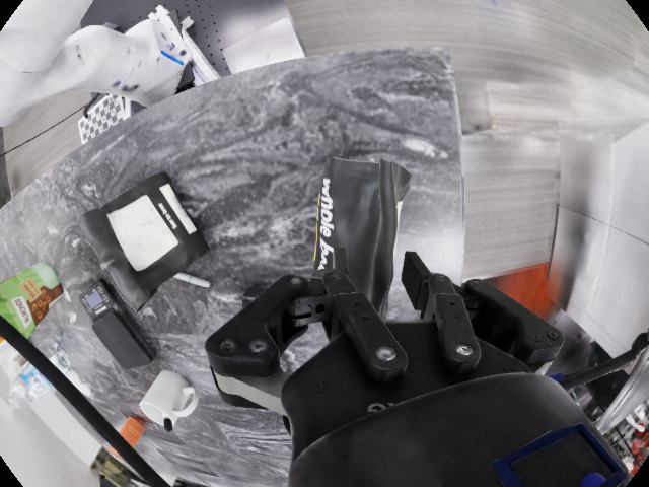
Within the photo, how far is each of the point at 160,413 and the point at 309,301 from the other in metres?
0.559

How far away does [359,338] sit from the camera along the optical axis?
2.97 inches

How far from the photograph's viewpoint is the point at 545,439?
1.9 cm

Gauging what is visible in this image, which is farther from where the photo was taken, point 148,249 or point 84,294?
point 84,294

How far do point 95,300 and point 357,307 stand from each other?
0.563 meters

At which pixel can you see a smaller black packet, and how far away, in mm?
[138,235], 253 mm

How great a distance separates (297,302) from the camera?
0.115 metres

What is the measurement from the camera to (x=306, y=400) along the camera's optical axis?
6.0 centimetres

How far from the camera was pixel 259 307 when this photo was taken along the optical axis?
95 mm

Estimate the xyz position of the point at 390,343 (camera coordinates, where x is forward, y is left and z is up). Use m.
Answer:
(0.073, -0.019, -0.029)

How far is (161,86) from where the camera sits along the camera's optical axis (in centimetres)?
38.9

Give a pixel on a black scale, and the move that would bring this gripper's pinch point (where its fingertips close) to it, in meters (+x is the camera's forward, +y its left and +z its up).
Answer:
(130, 351), offset (0.237, 0.421, -0.205)

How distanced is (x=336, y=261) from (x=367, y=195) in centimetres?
5.3

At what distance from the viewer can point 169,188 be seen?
302 millimetres

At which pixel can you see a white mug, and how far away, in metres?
(156, 401), 0.372 metres

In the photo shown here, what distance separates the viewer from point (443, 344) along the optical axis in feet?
0.238

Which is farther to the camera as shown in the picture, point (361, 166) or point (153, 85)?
point (153, 85)

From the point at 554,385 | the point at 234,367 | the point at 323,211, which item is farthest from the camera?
the point at 323,211

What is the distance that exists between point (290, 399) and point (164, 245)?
28.6cm

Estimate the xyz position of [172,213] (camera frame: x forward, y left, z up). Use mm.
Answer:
(296, 190, 37)
